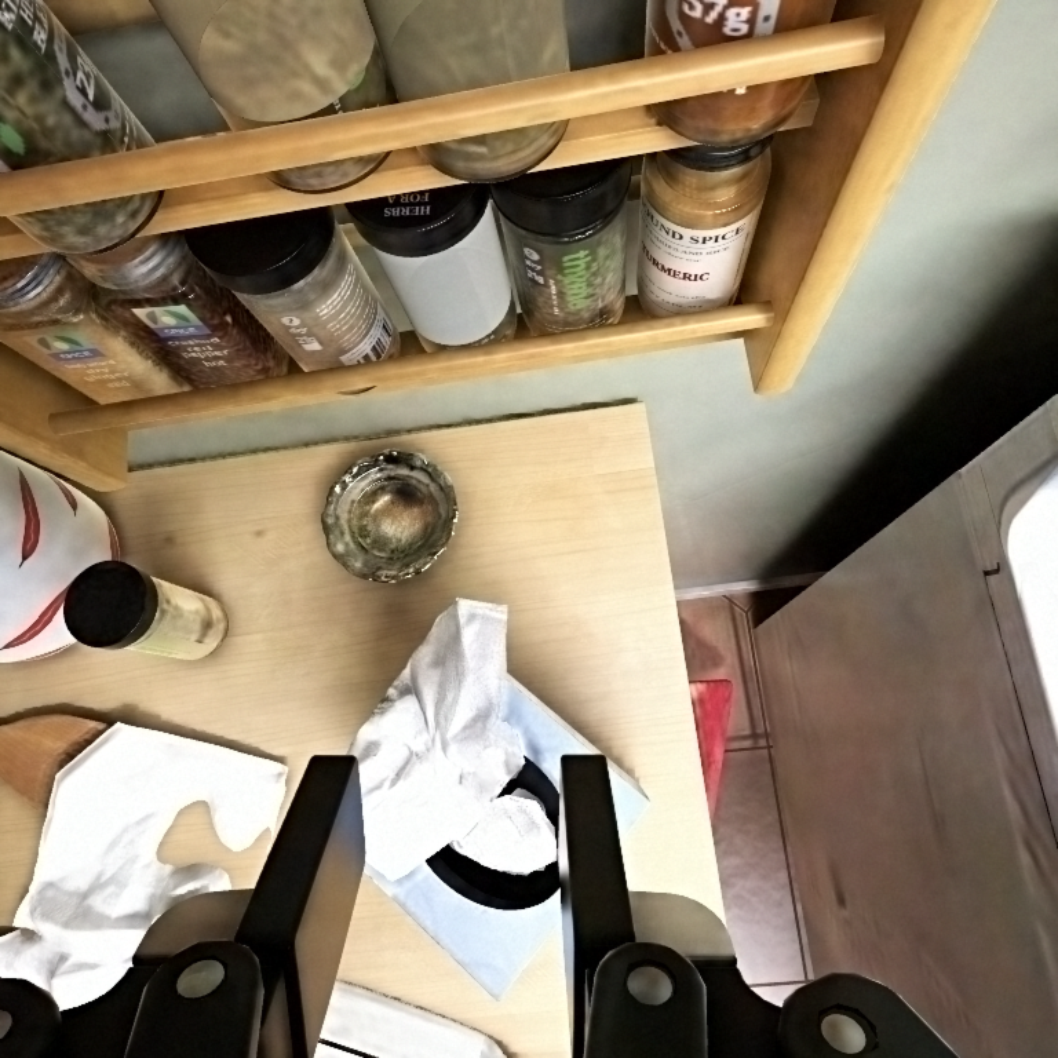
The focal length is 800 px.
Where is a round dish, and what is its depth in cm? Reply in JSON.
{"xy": [378, 514], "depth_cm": 56.0}
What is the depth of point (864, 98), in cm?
19.6
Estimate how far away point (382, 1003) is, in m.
0.48
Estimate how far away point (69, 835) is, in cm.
51.0
